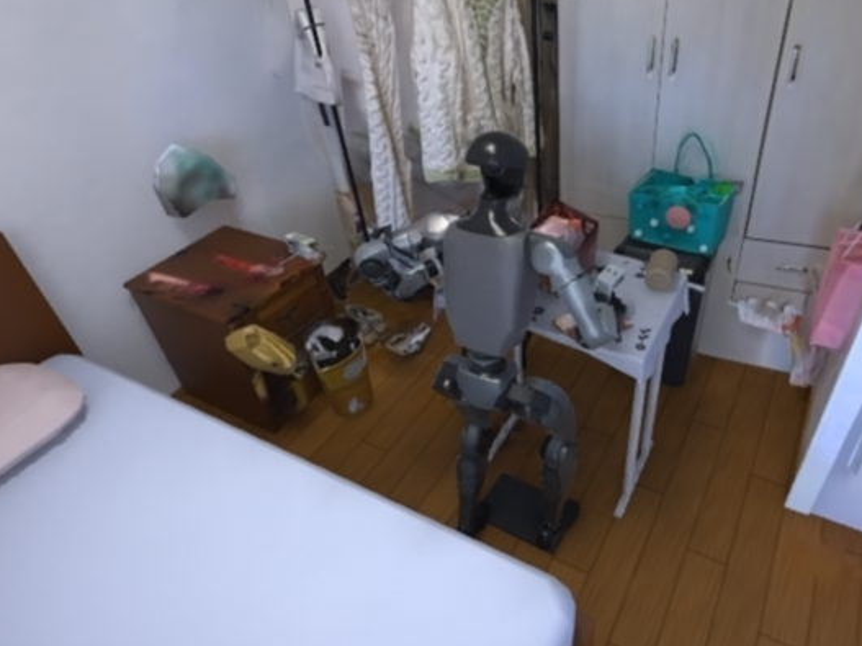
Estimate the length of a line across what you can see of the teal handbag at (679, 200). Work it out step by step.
True size ≈ 35.6 cm
Opposite edges: (650, 170), (720, 243)
Apparent size = √((720 - 650)² + (243 - 170)²) = 101 px
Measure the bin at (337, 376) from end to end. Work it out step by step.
True size ≈ 39.1 cm
Opposite edges: (326, 320), (365, 412)
Apparent size = √((365 - 326)² + (412 - 320)²) = 100 px
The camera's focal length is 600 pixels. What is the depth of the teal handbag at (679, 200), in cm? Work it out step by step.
Depth = focal length × true size / apparent size = 600 × 35.6 / 101 = 211.5 cm
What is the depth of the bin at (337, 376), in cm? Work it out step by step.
Depth = focal length × true size / apparent size = 600 × 39.1 / 100 = 234.6 cm
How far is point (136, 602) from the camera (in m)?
1.27
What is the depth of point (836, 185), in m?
1.92
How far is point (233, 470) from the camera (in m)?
1.54
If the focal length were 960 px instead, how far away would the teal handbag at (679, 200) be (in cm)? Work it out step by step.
Depth = focal length × true size / apparent size = 960 × 35.6 / 101 = 338.4 cm
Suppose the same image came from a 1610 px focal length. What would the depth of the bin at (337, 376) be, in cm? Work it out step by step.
Depth = focal length × true size / apparent size = 1610 × 39.1 / 100 = 629.5 cm
